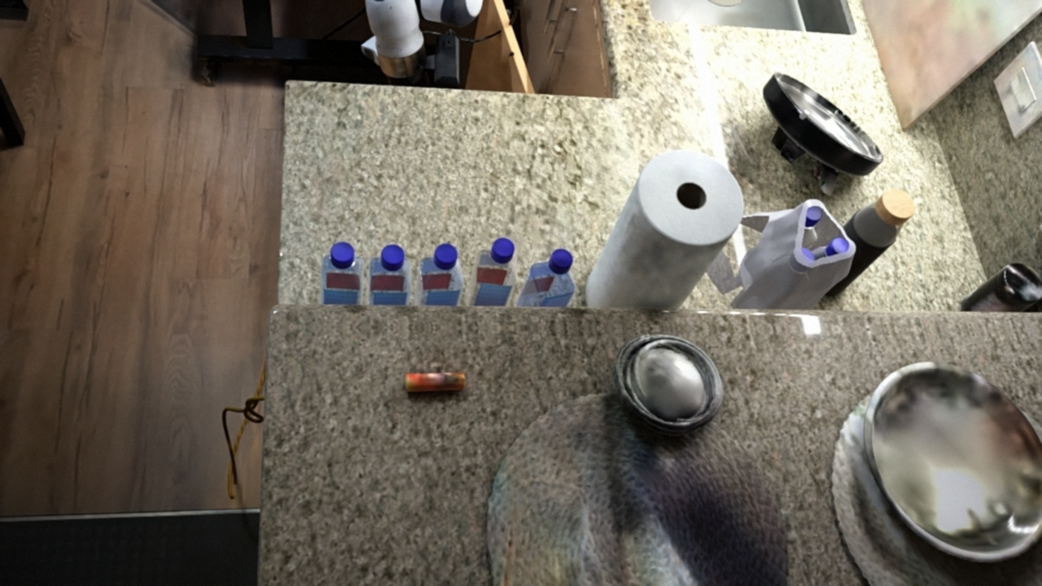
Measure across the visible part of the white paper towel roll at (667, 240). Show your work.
True size ≈ 13.9 cm
Endpoints: (618, 216), (712, 263)
Apparent size = √((712 − 618)² + (263 − 216)²) = 105 px
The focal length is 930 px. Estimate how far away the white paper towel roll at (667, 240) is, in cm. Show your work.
Depth = focal length × true size ÷ apparent size = 930 × 13.9 ÷ 105 = 123.1 cm
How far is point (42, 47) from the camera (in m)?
2.47
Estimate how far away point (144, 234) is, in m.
2.27
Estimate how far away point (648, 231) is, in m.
1.18
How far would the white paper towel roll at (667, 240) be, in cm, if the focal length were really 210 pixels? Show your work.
Depth = focal length × true size ÷ apparent size = 210 × 13.9 ÷ 105 = 27.8 cm
